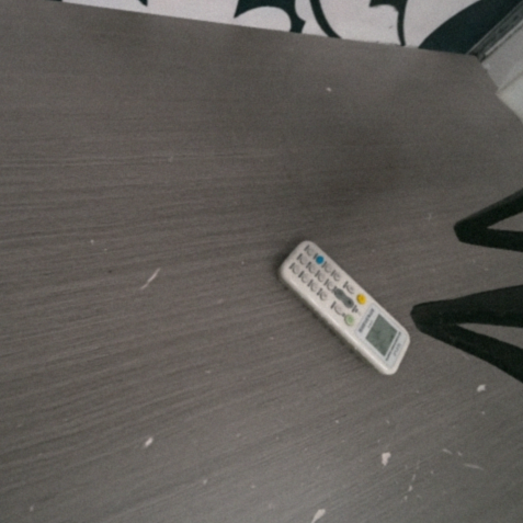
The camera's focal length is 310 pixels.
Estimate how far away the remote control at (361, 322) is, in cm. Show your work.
Real span ≈ 13.2 cm
Edge pixels: (289, 254), (401, 360)
Span in the image = √((401 − 289)² + (360 − 254)²) = 154 px
Depth = focal length × real span / span in the image = 310 × 13.2 / 154 = 26.6 cm
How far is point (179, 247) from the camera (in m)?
0.274
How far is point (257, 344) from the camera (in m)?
0.261
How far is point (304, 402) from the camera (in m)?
0.253
